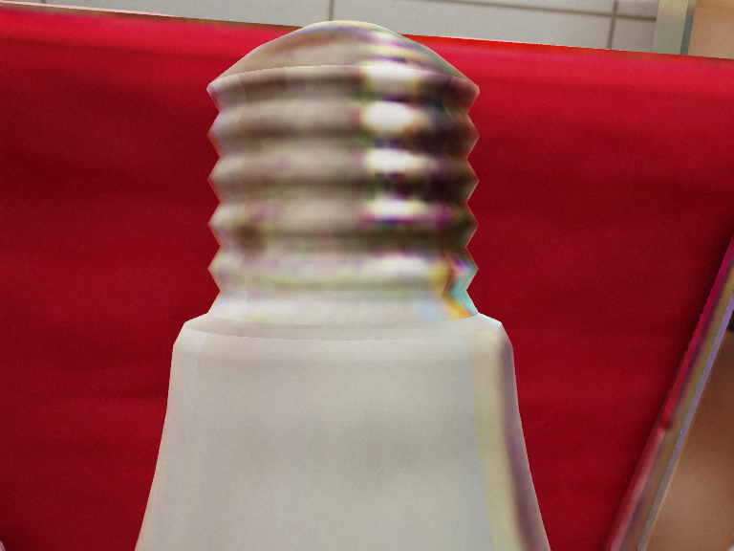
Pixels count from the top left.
Prompt: For this image, determine the depth of the white light bulb at [290, 374]. Give it in m. Just the number.
Response: 0.066

Prompt: For this image, determine the depth of the magazine at [680, 392]. Give it in m. Just the number.
Response: 0.183

Prompt: For this image, determine the depth of pixel [491, 324]. Give it in m. Just the number.
Response: 0.077

Prompt: For this image, determine the depth of pixel [681, 203]. Give it in m. Just the number.
Response: 0.176

Prompt: For this image, determine the depth of pixel [710, 89]. Give it in m. Just the number.
Response: 0.169

